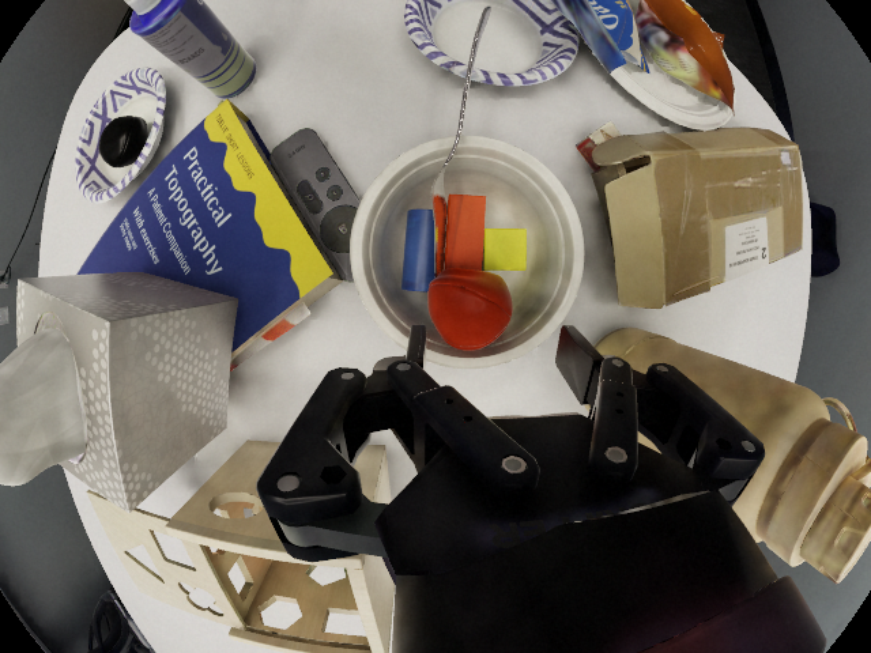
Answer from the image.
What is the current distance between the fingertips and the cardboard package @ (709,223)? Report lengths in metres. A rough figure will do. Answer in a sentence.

The Euclidean distance from the gripper fingertips to the cardboard package @ (709,223) is 0.22 m.

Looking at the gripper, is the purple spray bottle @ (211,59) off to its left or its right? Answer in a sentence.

From the hand's current position, the purple spray bottle @ (211,59) is to the left.

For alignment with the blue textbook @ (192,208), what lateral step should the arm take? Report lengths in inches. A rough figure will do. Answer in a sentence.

The off-center distance of the blue textbook @ (192,208) from the gripper centerline is 9 in left.

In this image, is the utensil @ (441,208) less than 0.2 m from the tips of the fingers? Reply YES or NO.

YES

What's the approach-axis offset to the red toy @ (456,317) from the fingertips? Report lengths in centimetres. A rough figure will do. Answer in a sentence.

The remaining forward travel before the fingers are even with the red toy @ (456,317) is 4 cm.

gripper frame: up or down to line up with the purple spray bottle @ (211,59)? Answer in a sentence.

For pointing at the purple spray bottle @ (211,59), the required vertical shift in the tool frame is up.

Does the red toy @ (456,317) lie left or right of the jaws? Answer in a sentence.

For alignment with the red toy @ (456,317), the direction of travel is left.

